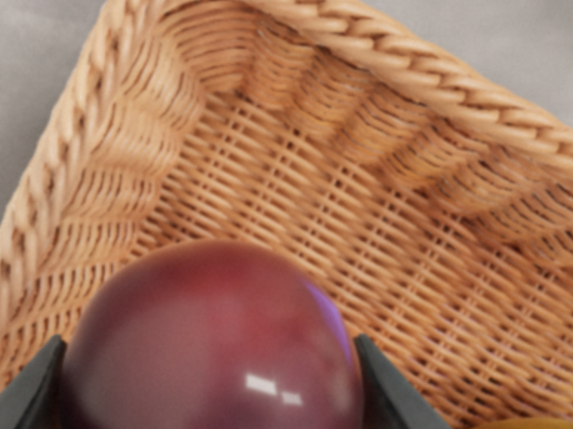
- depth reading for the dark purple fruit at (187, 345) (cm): 8.8
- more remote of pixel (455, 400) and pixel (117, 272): pixel (455, 400)
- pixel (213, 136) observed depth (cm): 21.1
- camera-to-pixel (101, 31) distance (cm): 14.6
